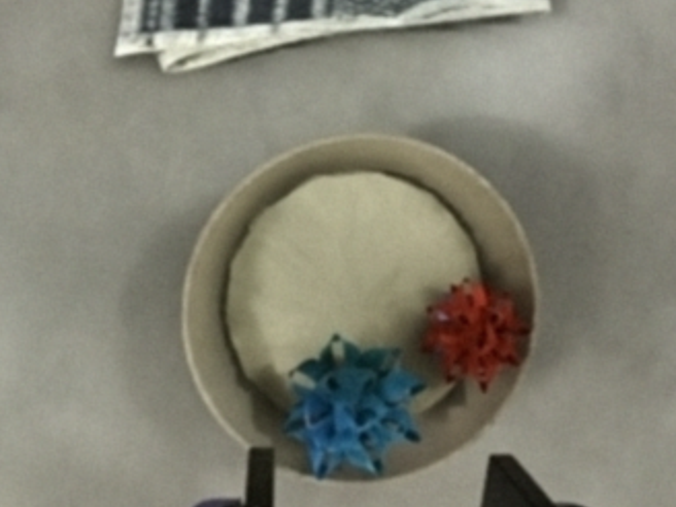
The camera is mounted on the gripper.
(1) Verify: the spot at pixel x=407, y=322 has smaller depth from the camera than the blue gift bow at x=347, y=419. (yes/no)
Solution: No.
(2) From this vantage point, how far off is the red gift bow at x=481, y=316, in millimetres?
Solution: 247 millimeters.
(3) Please tell me the depth of the spot at pixel x=316, y=221 as seen from the camera. In millimetres, please.
Solution: 265 millimeters.
